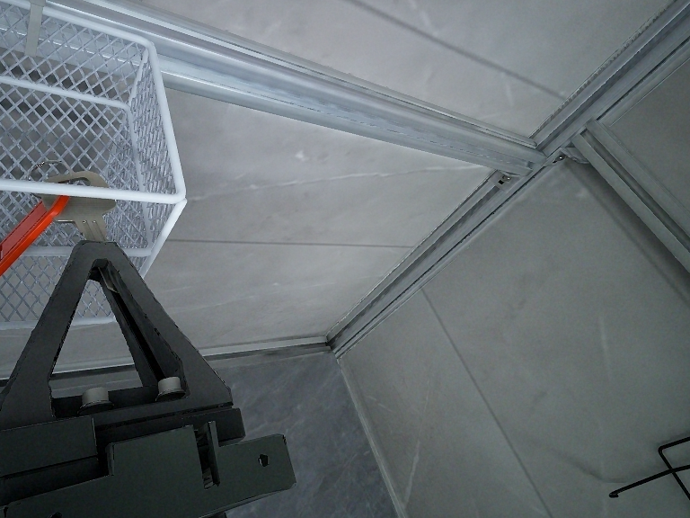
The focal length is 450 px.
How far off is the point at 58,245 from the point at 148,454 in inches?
13.22

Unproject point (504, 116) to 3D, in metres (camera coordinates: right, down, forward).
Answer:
(0.160, -0.144, 0.467)

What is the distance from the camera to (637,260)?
467 mm

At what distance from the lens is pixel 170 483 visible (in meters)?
0.10

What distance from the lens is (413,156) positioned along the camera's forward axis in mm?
463

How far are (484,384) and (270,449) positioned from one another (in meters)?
0.53

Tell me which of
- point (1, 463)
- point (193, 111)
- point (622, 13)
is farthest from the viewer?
point (622, 13)

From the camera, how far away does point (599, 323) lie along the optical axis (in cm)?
49.2

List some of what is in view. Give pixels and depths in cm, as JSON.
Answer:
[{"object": "key", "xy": [66, 208], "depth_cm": 16.8}]

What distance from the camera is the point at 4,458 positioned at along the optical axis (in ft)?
0.28

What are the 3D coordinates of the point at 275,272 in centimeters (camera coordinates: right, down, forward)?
(-8.5, 1.6, 54.6)

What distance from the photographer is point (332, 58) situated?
1.067 ft

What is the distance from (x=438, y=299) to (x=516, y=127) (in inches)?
10.19

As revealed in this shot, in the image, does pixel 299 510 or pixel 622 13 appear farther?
pixel 299 510

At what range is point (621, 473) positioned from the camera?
1.561ft

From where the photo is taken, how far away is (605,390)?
487mm

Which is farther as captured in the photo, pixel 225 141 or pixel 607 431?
pixel 607 431

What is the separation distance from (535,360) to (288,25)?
1.480ft
